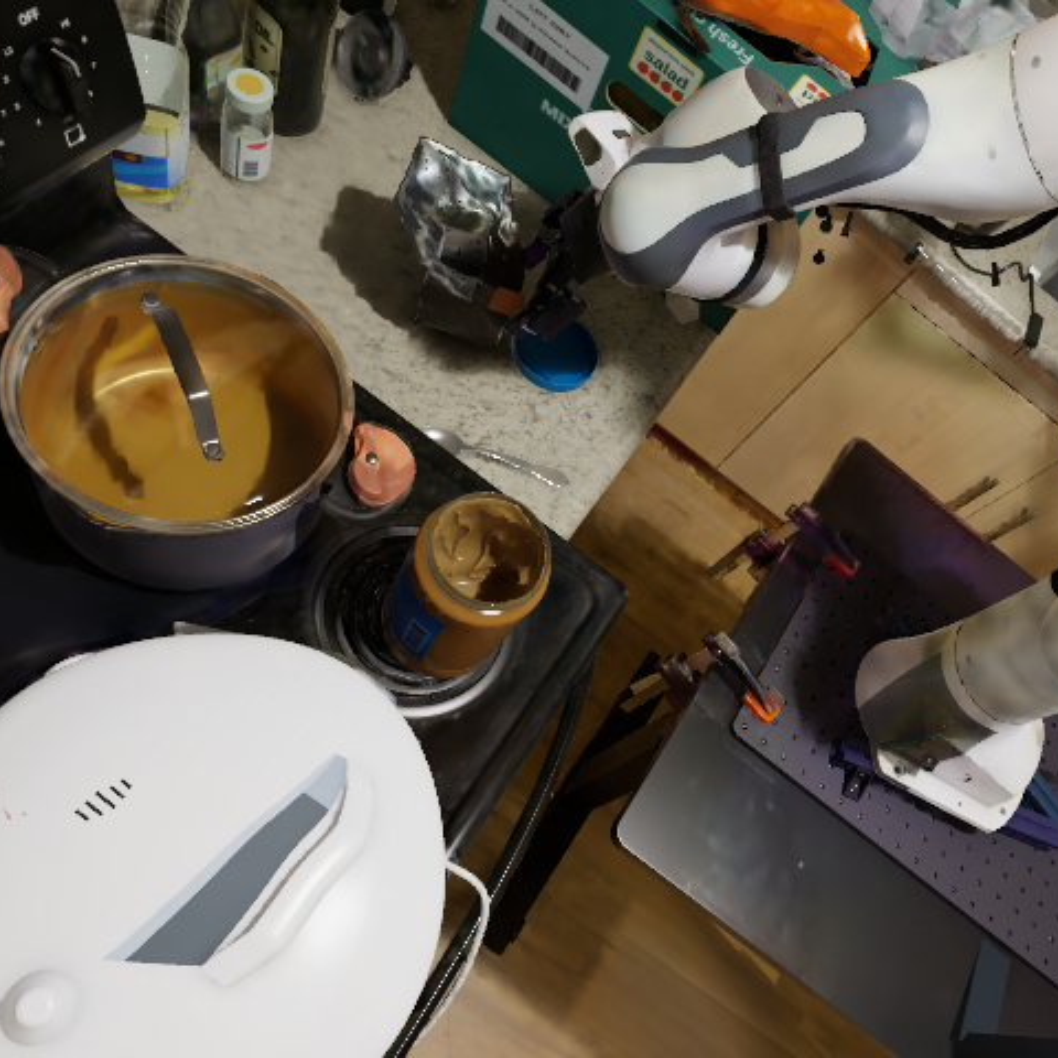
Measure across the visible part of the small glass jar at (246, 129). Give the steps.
Real span ≈ 12.0 cm
Edge pixels: (246, 68), (246, 187)
Span in the image = 187 − 68 = 119 px
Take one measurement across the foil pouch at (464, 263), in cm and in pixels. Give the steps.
Real span ≈ 20.6 cm
Edge pixels: (445, 145), (478, 345)
Span in the image = √((478 − 445)² + (345 − 145)²) = 203 px
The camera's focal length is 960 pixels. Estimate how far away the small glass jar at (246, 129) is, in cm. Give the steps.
Depth = focal length × real span / span in the image = 960 × 12.0 / 119 = 96.8 cm
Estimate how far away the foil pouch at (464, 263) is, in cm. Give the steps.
Depth = focal length × real span / span in the image = 960 × 20.6 / 203 = 97.4 cm
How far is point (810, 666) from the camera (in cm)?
102.8
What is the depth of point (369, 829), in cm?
50.3
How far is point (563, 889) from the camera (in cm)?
169.5
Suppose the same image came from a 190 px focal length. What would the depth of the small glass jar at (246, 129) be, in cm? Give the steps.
Depth = focal length × real span / span in the image = 190 × 12.0 / 119 = 19.2 cm
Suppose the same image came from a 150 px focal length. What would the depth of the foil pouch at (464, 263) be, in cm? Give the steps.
Depth = focal length × real span / span in the image = 150 × 20.6 / 203 = 15.2 cm
